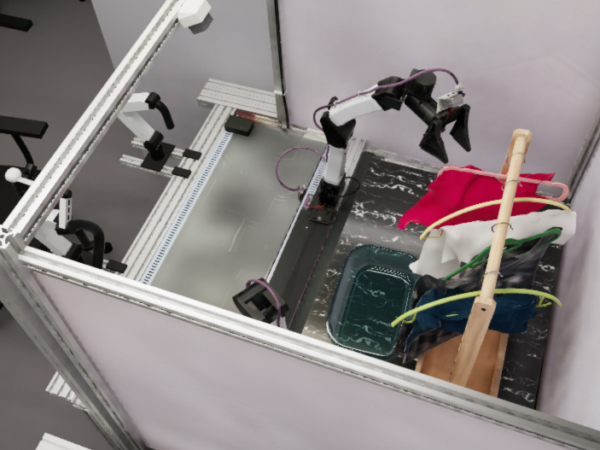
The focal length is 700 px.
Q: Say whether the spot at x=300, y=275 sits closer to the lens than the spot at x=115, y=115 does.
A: No.
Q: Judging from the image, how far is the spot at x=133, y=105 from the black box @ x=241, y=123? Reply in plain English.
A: In the real scene, the spot at x=133, y=105 and the black box @ x=241, y=123 are separated by 0.44 m, point to point.
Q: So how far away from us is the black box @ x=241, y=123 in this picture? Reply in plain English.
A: Seen from the camera, the black box @ x=241, y=123 lies at a depth of 2.62 m.
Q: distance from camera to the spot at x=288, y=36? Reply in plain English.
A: Seen from the camera, the spot at x=288, y=36 lies at a depth of 2.33 m.
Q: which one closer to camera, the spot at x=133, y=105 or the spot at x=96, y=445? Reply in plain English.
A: Depth-wise, of the spot at x=133, y=105 and the spot at x=96, y=445, the nearer is the spot at x=133, y=105.
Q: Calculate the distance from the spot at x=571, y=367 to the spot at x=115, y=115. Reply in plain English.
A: The spot at x=115, y=115 lies at a distance from the spot at x=571, y=367 of about 1.23 m.
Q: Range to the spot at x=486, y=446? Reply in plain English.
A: From the lens, the spot at x=486, y=446 is about 1.16 m away.
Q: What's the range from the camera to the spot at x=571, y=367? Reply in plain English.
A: The scene depth at the spot at x=571, y=367 is 1.73 m.
